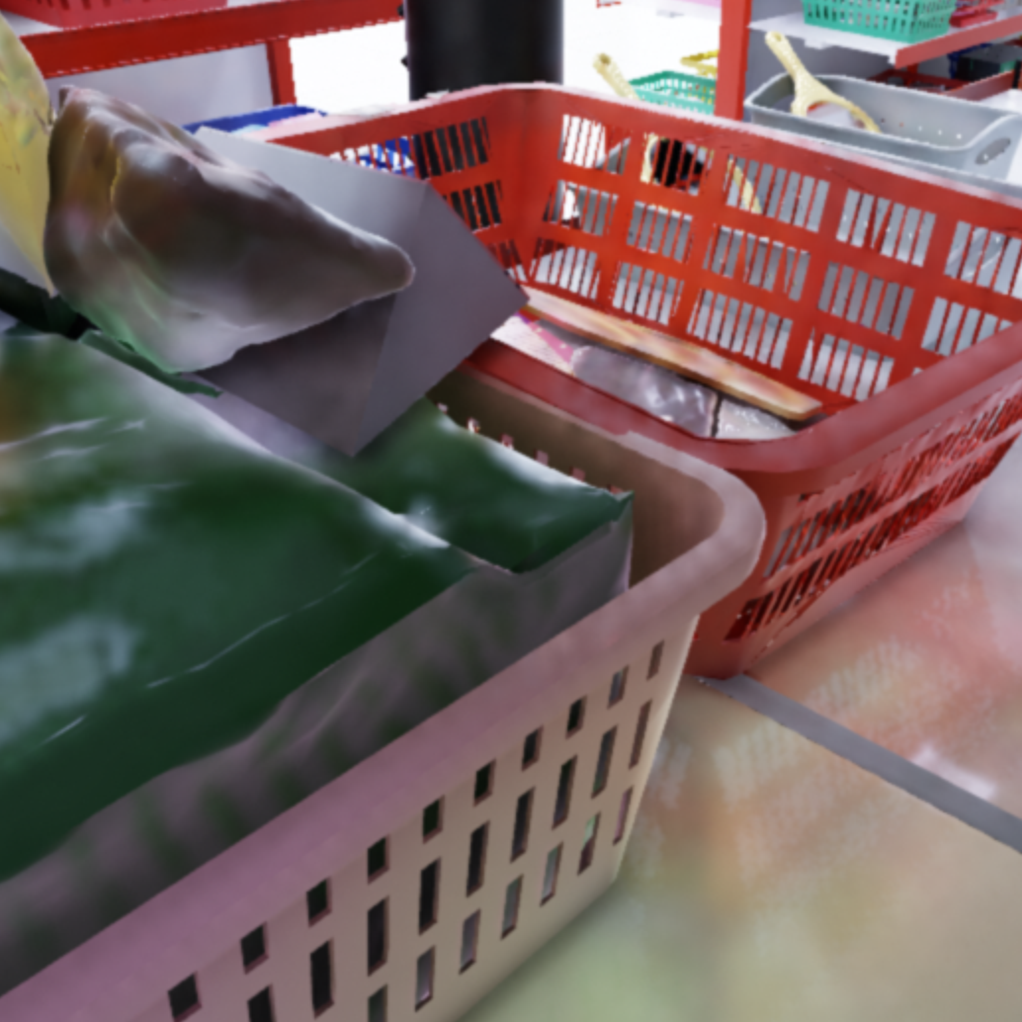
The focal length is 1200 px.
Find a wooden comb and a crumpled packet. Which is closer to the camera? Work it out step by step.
Wooden comb: pixel (720, 376), depth ≈ 54.7 cm
Crumpled packet: pixel (204, 269), depth ≈ 27.7 cm
Depths: 27.7 < 54.7
Closer to the camera: crumpled packet
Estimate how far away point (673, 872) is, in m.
0.353
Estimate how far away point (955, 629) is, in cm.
45.9
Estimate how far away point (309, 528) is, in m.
0.237
